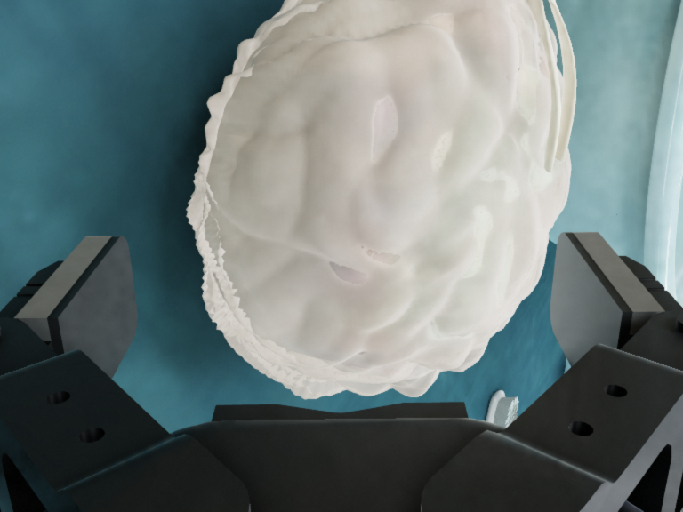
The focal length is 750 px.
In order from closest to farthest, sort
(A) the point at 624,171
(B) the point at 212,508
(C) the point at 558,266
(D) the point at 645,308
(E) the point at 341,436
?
(B) the point at 212,508
(E) the point at 341,436
(D) the point at 645,308
(C) the point at 558,266
(A) the point at 624,171

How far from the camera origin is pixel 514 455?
0.068m

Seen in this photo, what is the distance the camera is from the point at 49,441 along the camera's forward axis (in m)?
0.076

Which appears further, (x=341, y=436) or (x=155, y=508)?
(x=341, y=436)

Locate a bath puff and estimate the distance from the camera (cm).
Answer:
(435,228), 16.0 cm

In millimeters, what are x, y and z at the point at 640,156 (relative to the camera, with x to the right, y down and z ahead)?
(103, -34, 252)

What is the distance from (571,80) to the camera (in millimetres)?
187

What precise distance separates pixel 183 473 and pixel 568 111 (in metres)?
0.150

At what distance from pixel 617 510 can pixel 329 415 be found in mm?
35

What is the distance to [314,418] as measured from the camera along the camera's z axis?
0.090 metres

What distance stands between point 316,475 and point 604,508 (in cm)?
2.9

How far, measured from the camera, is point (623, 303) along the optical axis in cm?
11.5

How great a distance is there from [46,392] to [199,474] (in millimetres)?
27

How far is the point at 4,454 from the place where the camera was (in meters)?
0.085

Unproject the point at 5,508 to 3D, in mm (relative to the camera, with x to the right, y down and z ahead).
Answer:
(-41, 31, 93)

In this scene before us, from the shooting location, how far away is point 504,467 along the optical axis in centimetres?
6.7

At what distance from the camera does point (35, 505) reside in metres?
0.091

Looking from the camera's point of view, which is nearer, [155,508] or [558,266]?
[155,508]
